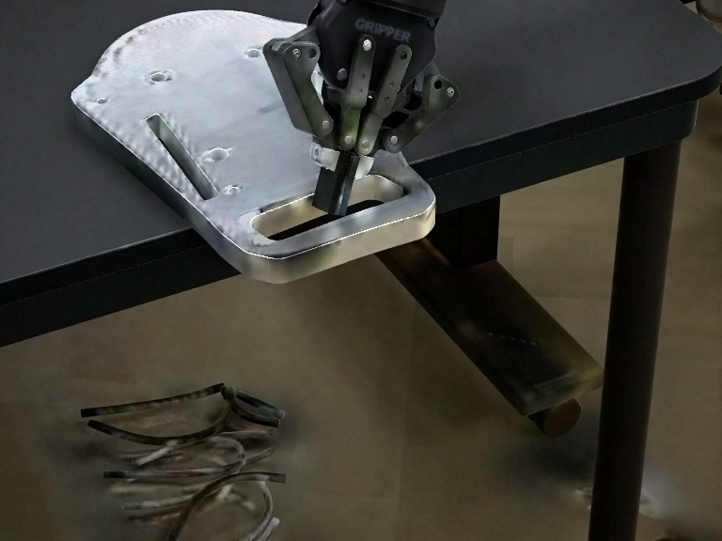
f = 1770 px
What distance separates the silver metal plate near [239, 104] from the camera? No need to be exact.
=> 1.1m
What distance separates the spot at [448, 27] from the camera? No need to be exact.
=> 1.3m
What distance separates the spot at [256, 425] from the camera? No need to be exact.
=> 2.0m
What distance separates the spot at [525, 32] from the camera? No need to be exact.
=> 1.3m
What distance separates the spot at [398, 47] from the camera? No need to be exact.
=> 1.0m
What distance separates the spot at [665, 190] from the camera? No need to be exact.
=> 1.3m
